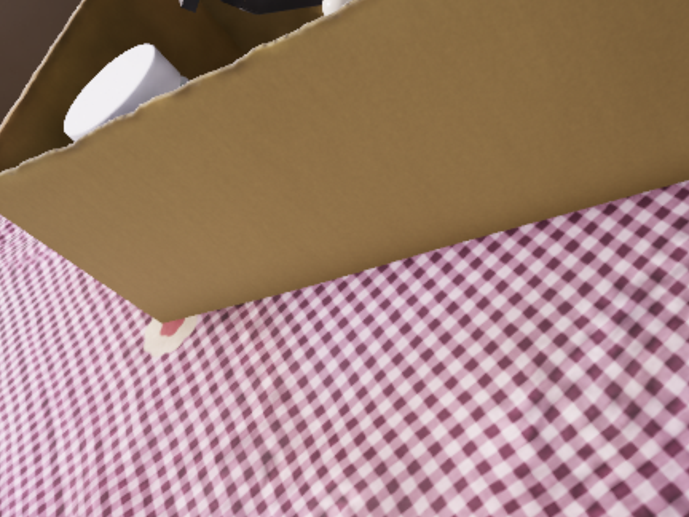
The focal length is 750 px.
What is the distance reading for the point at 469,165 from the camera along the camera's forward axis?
0.25 meters

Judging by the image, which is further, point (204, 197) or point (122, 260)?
point (122, 260)

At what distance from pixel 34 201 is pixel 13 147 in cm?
3.7

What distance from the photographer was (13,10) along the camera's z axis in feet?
5.50

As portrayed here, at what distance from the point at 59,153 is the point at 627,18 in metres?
0.20

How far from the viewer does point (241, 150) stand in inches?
10.24

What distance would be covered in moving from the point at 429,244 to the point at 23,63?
5.516 ft

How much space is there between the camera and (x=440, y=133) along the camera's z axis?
24.0 cm

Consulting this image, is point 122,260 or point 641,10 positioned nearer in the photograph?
point 641,10

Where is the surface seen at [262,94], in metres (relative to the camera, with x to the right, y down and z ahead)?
(-0.026, -0.051, 0.237)

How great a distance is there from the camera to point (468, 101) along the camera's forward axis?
0.23 metres

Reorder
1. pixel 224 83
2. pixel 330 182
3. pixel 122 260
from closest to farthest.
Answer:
pixel 224 83
pixel 330 182
pixel 122 260

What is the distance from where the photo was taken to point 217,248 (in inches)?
12.26

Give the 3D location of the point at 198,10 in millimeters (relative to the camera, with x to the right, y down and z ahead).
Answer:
(-87, -148, 457)

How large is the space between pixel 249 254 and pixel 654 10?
18.0 cm

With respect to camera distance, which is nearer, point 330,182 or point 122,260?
point 330,182

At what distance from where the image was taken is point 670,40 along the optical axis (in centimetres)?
19.9

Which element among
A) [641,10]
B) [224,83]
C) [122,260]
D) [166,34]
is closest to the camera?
[641,10]

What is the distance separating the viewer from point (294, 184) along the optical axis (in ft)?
0.89

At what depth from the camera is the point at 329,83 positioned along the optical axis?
0.23 m

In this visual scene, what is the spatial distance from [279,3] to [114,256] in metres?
0.13

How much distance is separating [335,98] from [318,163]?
0.104ft

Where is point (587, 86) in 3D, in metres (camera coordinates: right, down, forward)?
(0.071, -0.050, 0.216)
